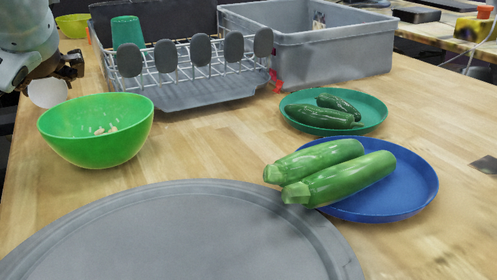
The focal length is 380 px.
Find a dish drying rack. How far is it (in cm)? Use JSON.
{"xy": [190, 74], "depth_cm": 81.5}
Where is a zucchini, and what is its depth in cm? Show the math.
Position in the image: (331, 186)
Endpoints: (333, 166), (346, 198)
Span in pixels = sqrt((346 - 333)^2 + (198 - 166)^2) = 35 px
Real span ≈ 3.8 cm
Distance = focal length * real span / span in pixels = 380 * 3.8 / 35 = 41.3 cm
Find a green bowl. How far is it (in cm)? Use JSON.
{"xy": [108, 150], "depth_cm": 50.1}
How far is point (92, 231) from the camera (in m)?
0.43
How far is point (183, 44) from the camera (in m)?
0.67
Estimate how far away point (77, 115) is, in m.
0.60
